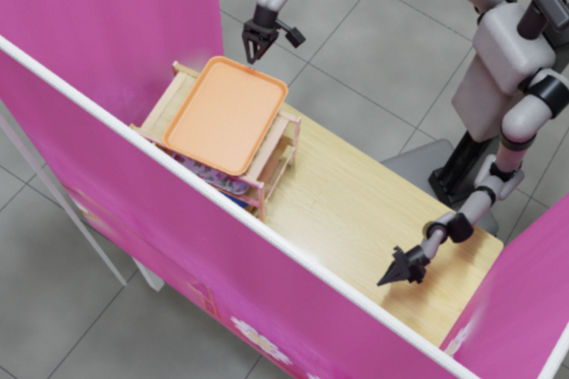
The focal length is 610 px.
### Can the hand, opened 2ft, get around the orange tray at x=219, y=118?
Yes.

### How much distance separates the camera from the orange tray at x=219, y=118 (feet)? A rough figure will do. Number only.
5

